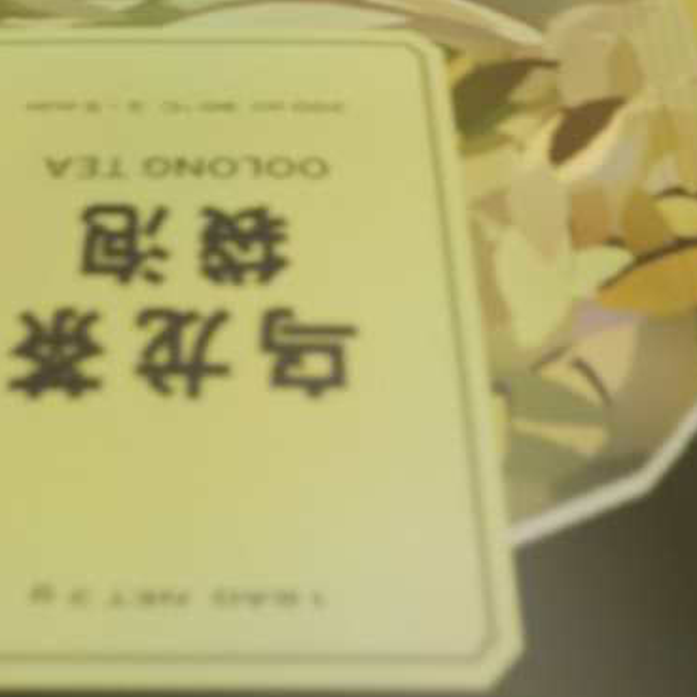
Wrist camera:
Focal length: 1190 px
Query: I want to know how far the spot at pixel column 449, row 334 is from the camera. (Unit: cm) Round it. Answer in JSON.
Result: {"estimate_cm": 8}
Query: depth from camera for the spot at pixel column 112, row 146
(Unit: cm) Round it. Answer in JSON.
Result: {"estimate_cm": 8}
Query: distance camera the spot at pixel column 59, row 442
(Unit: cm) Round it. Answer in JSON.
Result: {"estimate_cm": 7}
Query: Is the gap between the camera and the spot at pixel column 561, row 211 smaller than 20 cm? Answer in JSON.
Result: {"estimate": true}
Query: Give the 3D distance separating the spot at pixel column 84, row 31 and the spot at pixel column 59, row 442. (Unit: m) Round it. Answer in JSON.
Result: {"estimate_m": 0.03}
